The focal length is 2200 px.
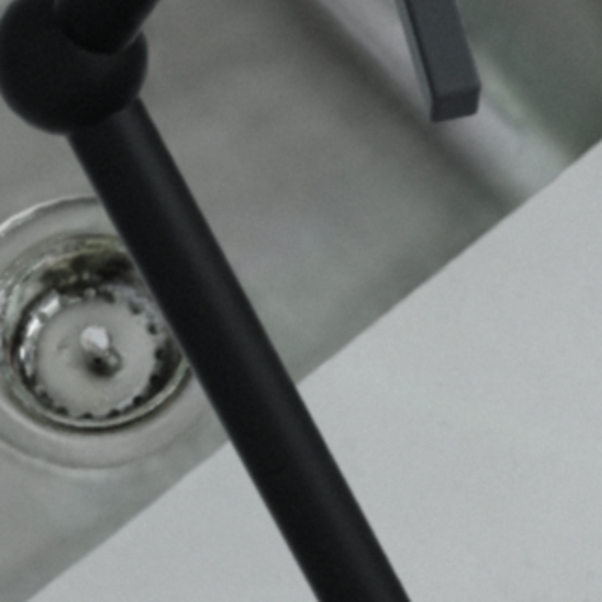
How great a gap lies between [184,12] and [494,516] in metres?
0.323

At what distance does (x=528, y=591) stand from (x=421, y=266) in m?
0.232

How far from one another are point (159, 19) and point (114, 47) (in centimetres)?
58.9

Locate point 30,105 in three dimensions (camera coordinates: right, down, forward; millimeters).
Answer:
(-42, -31, 342)

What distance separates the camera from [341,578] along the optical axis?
0.364 meters

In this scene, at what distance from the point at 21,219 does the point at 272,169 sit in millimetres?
104

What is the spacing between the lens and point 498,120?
0.904 metres

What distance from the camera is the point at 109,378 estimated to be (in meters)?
0.889

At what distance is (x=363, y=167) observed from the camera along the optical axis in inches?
35.43

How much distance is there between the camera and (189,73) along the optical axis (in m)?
0.912

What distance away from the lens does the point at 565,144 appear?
88.9 cm

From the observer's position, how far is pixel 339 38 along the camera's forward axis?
3.028 feet

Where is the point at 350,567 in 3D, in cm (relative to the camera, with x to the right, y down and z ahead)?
(0.8, 4.4, 36.4)

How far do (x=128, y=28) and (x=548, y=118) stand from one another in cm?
57.0

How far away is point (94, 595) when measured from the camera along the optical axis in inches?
26.25

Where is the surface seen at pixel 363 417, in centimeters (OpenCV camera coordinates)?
(2.0, 3.7, 69.5)

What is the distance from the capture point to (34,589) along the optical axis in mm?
820
